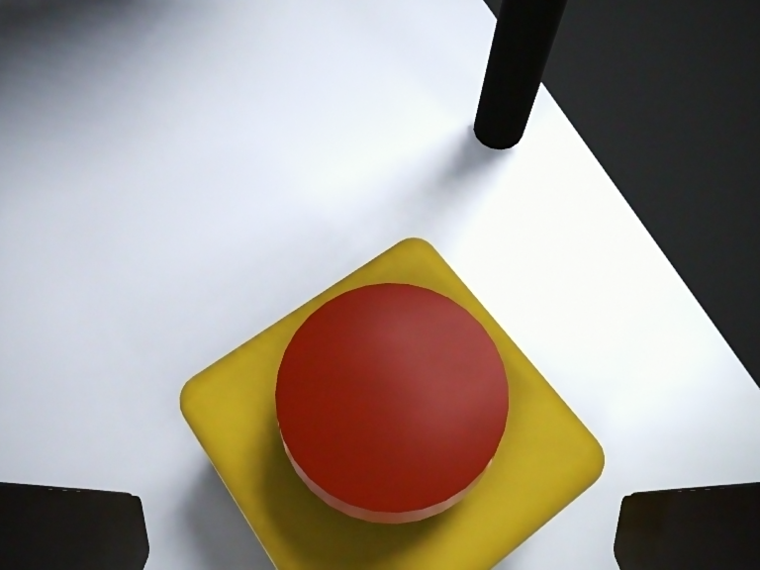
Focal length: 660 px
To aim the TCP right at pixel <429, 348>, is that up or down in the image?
Up
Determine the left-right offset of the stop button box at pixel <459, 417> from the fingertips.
Right: 0.5 inches
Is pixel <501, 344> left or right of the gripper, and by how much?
Right: 1.0 inches
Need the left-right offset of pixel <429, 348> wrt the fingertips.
Right: 0.3 inches
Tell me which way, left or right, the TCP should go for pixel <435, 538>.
Right
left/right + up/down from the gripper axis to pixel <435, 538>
Right: 0.4 inches / down: 0.9 inches
